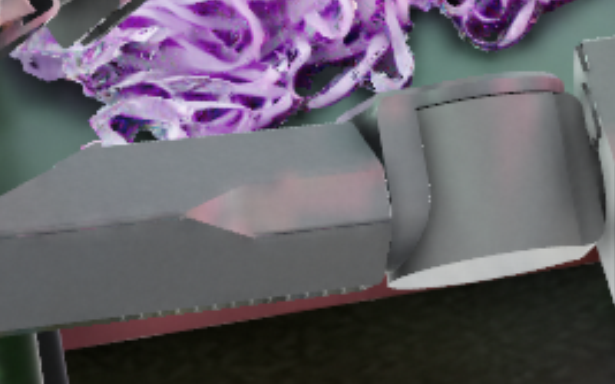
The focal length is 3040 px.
**How far is point <134, 201> from where the picture was taken?**
Depth: 1.63 m.

**Of point <434, 125> and point <406, 81>, which has the smaller depth?**
Point <434, 125> is nearer.

**Any idea how far point <434, 125> is from point <261, 83>?**
Best guess: 0.45 m.

**Quick one: depth of point <120, 37>?**
I'd estimate 2.15 m.

